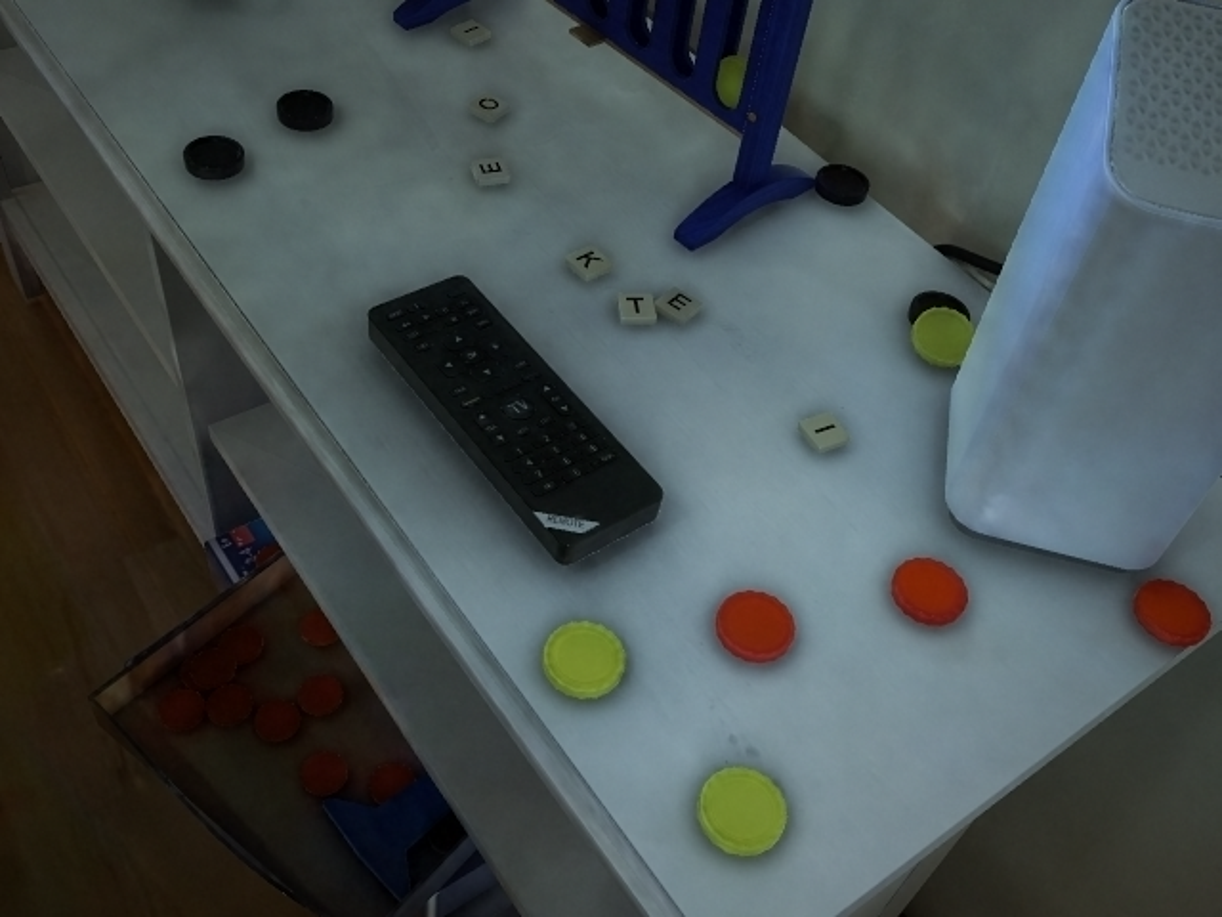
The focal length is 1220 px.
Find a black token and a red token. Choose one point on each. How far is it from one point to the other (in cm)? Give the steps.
Black token: pixel (220, 159), depth ≈ 65.6 cm
Red token: pixel (749, 629), depth ≈ 49.7 cm
Offset across the image ≈ 35.1 cm
Depth offset = 65.6 − 49.7 = 15.9 cm
Straight-line distance = √(offset across the image² + depth offset²) = √(35.1² + 15.9²) = 38.5 cm
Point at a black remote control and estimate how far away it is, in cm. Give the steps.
Location: (529, 446)
Opposite edges: (466, 455), (557, 374)
Size in pixels = √((557 − 466)² + (455 − 374)²) = 122 px
Real size ≈ 5.7 cm
Distance = focal length × real size / size in pixels = 1220 × 5.7 / 122 = 57.0 cm
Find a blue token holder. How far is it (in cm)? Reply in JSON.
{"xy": [753, 186], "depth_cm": 66.9}
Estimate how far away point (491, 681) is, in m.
0.482
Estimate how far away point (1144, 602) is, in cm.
53.0
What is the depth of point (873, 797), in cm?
46.0
